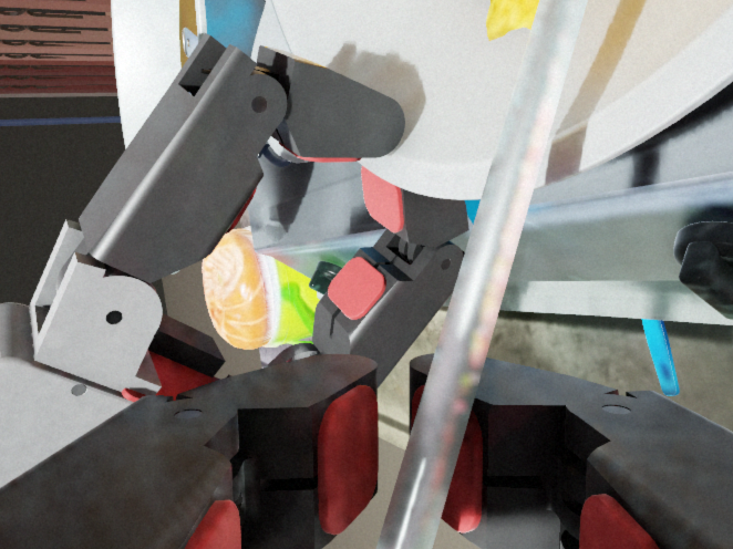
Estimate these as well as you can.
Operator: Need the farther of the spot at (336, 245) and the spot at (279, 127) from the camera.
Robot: The spot at (336, 245)
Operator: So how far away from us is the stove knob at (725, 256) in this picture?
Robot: Roughly 25.7 centimetres
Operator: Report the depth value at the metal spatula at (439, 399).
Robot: Roughly 13.5 centimetres
